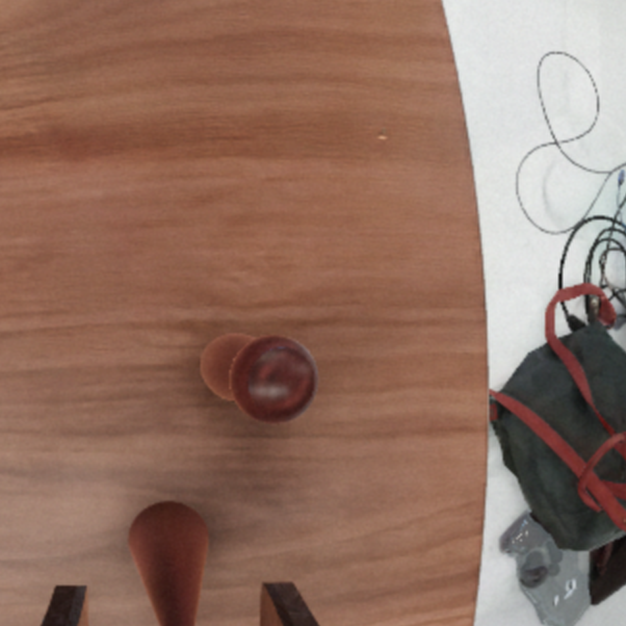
The photo places the rucksack at [557, 407] at a depth of 0.999 m.
A straight line from the tall thin brown cone at [172, 594] to the rucksack at [557, 407] would be 0.989 m long.
The z-distance from the camera to the tall thin brown cone at [172, 594] is 0.125 m.
The z-distance from the camera to the point at [257, 103] is 0.189 m.
The camera's distance to the point at [187, 170] comes out to 0.182 m.
The distance from the camera to the point at [330, 101] is 0.196 m.
The scene depth at the point at [366, 147] is 0.198 m.
From the viewpoint of this photo, the point at [370, 393] is 0.195 m away.
